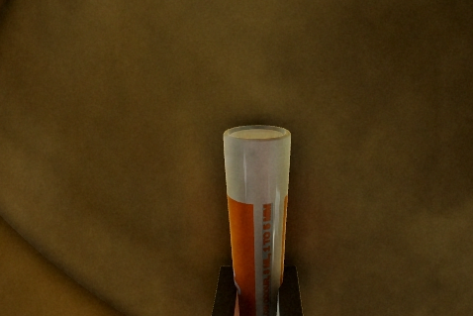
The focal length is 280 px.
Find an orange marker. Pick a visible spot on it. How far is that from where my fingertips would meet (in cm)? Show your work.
Where the fingertips would meet: pixel (259, 284), depth ≈ 10.8 cm
Orange marker: pixel (255, 280), depth ≈ 8.5 cm
Ahead = object depth - fingertip depth = 8.5 - 10.8 = -2.3 cm
Right of the fingertips ≈ -0.1 cm
Down from the fingertips ≈ -0.9 cm
Straight-line distance = sqrt(ahead^2 + right^2 + down^2) = sqrt((-2.3)^2 + (-0.1)^2 + (-0.9)^2) = 2.5 cm
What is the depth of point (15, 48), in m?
0.067
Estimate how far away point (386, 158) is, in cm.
8.8
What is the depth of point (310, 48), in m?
0.074
